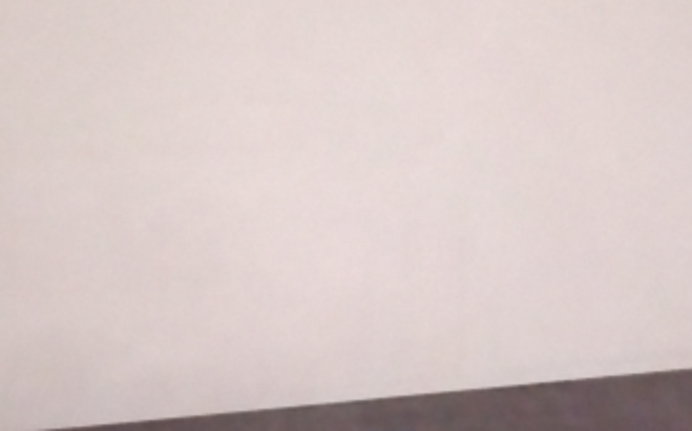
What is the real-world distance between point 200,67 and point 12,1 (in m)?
0.116

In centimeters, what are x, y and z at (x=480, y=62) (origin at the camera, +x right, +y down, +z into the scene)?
(10.2, -10.9, 39.4)

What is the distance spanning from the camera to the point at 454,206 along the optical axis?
0.420 meters

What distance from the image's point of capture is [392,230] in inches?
16.61

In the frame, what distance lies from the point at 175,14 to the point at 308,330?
0.827 feet

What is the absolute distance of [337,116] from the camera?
0.396 meters

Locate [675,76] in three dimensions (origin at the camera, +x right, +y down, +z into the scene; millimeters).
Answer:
(261, -106, 406)

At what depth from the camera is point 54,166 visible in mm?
392

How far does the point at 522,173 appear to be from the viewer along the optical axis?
1.370ft

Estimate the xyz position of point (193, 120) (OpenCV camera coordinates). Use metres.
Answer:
(-0.105, -0.063, 0.390)

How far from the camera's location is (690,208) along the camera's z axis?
1.433 feet

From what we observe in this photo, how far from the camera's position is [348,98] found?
1.291 feet

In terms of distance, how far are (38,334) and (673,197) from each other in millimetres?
536

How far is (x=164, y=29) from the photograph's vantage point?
375mm

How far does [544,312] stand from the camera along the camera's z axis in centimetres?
45.2
